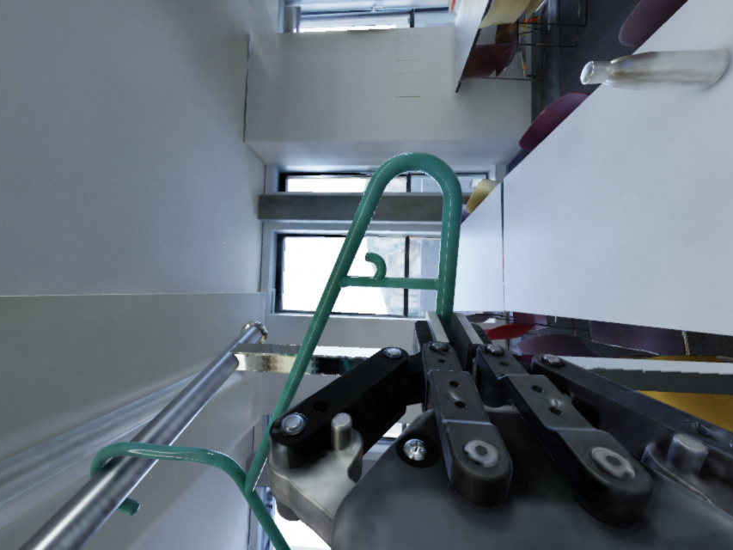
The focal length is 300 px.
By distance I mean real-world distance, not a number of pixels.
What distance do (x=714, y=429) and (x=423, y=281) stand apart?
3.99 inches

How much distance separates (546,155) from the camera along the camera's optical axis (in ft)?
4.222

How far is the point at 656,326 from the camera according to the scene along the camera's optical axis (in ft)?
2.503

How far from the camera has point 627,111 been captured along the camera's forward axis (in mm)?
870

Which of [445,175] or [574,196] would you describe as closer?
[445,175]

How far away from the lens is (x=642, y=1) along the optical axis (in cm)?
80.7

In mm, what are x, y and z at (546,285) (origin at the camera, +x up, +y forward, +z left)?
(-45, 1262, -738)

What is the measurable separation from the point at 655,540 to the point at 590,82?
0.875 meters

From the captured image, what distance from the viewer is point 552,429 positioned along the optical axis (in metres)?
0.071

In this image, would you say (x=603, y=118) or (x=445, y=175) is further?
(x=603, y=118)

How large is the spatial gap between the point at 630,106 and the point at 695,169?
0.986ft

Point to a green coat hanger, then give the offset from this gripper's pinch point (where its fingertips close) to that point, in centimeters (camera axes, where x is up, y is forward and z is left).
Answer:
[350,251], offset (4.1, -1.6, 4.9)

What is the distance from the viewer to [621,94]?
0.893 metres

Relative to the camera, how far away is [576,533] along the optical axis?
0.057m

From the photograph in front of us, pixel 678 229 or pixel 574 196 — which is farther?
pixel 574 196

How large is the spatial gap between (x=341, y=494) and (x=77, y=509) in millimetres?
208

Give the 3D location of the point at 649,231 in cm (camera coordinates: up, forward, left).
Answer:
(11.0, 79.1, -71.9)

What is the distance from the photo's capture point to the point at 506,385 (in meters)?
0.093
